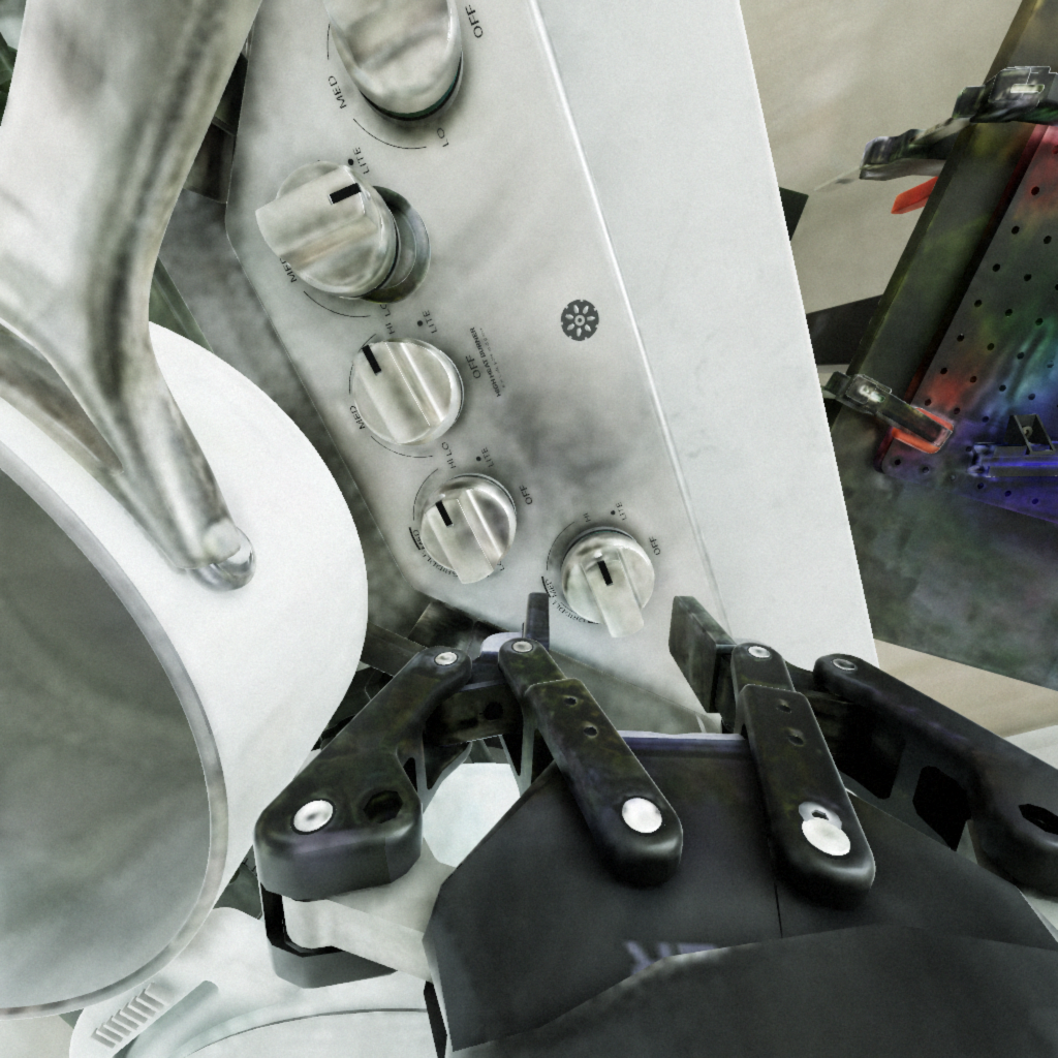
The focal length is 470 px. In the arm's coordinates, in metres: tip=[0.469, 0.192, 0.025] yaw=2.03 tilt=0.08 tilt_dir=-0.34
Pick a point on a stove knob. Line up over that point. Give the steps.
Stove knob: at (387, 393)
Spot straight below the gripper: (601, 580)
Error right in the picture ≈ -0.084 m
Error up in the picture ≈ 0.073 m
Picture right, in the arm's axes = (cos(yaw), sin(yaw)) = (cos(2.03), sin(2.03)) = (-0.443, 0.896)
Picture up, in the arm's axes = (-sin(yaw), cos(yaw)) = (-0.896, -0.443)
Move = error right × picture right + error up × picture up = -0.084 × (-0.443, 0.896) + 0.073 × (-0.896, -0.443) = (-0.028, -0.108) m
Target = tip + move = (0.469, 0.192) + (-0.028, -0.108) = (0.441, 0.084) m
Length of the move = √((-0.028)² + (-0.108)²) = 0.112 m
Already lined up (within 0.02 m)? 0.112 ≥ 0.02, so no
